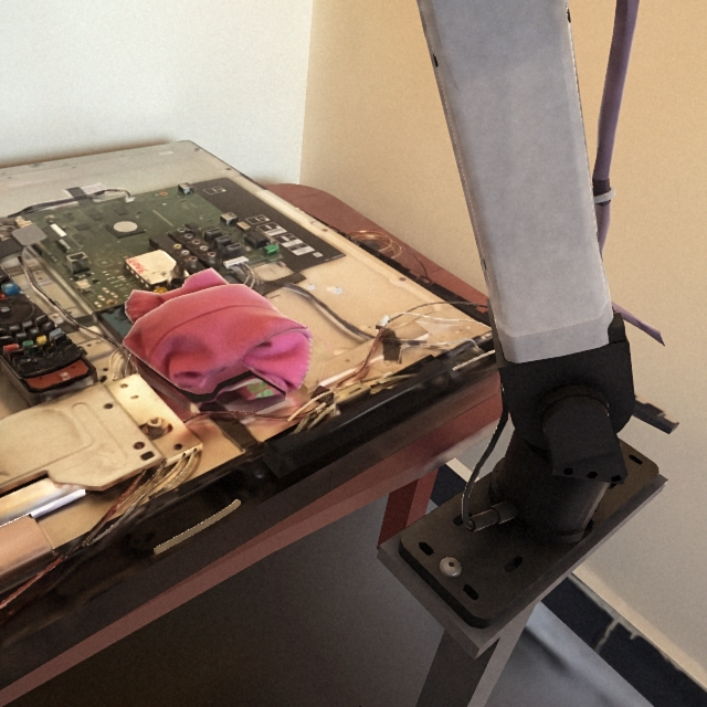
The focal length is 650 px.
Input: I'd like the distance from the camera to the long black bar seen at (48, 392).
Output: 46.0 cm
Input: If I'm looking through this camera, how far away is the metal plate seen at (91, 428)?
Output: 44.6 cm
Input: Report the point-to-point distance between the surface at (12, 594) and the pink cloth seen at (210, 310).
Output: 23.2 cm
Input: From where the camera stands, is the surface at (495, 173) or the pink cloth seen at (210, 310) closer?
Output: the surface at (495, 173)
Input: From this vantage point, how far off is the surface at (12, 594)?
Output: 34.3 cm
